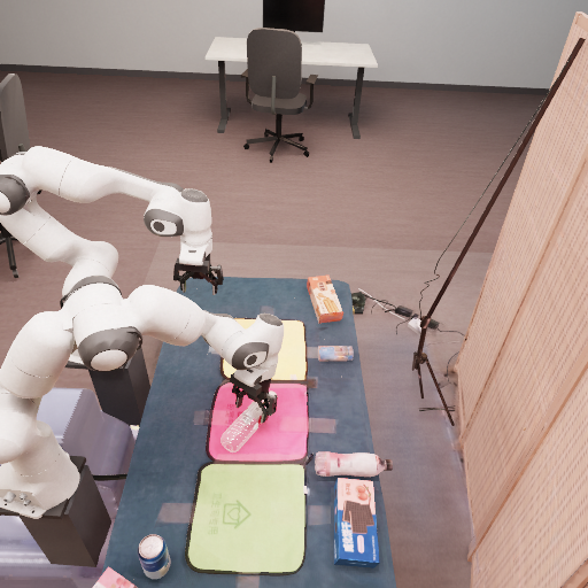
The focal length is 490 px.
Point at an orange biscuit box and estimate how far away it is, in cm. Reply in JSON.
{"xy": [326, 304], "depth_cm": 187.6}
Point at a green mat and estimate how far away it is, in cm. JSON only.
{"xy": [230, 502], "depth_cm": 131.5}
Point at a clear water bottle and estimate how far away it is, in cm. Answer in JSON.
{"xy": [253, 423], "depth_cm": 144.6}
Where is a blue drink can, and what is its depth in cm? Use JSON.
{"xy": [153, 546], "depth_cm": 111.9}
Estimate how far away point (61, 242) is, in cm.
138.9
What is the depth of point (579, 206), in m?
1.415
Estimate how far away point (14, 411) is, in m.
1.053
